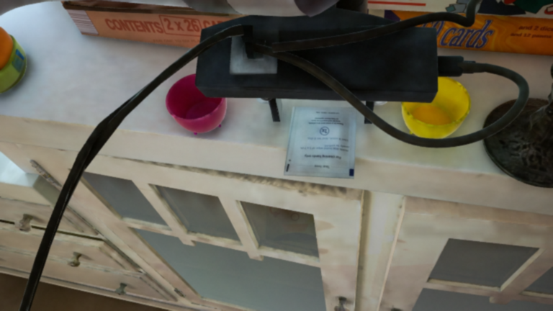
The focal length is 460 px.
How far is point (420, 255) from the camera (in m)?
0.605
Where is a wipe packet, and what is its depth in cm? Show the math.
Pixel: (317, 145)
Edges: (288, 139), (355, 143)
Span in pixels = sqrt((355 - 288)**2 + (143 - 139)**2) = 67 px
Physical span ~ 6.4 cm
Depth = focal length * physical span / span in pixels = 460 * 6.4 / 67 = 43.9 cm
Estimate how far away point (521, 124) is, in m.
0.397
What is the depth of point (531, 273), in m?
0.591
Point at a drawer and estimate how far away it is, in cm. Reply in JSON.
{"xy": [72, 250], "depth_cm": 103.2}
